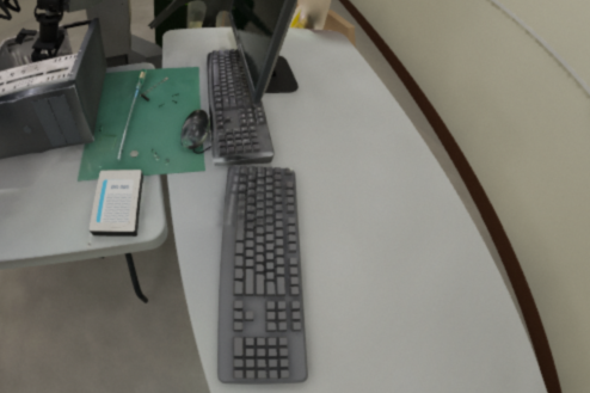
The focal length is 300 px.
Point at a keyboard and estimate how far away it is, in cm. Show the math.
Location: (258, 245)
Opposite edges: (219, 275), (301, 275)
Span in pixels = 301 - 219 = 82 px
Real span ≈ 15.3 cm
Distance from the camera = focal length · real span / span in pixels = 300 · 15.3 / 82 = 56.0 cm
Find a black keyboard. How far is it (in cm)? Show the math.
Location: (229, 106)
Opposite edges: (209, 108), (262, 105)
Span in pixels = √((262 - 209)² + (108 - 105)²) = 53 px
Real span ≈ 14.0 cm
Distance from the camera = focal length · real span / span in pixels = 300 · 14.0 / 53 = 79.2 cm
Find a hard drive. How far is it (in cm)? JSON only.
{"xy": [117, 213], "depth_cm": 52.5}
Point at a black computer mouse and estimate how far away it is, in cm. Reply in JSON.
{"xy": [191, 130], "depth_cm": 67.9}
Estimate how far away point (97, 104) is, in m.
0.681
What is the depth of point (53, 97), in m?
0.481
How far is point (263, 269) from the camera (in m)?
0.535
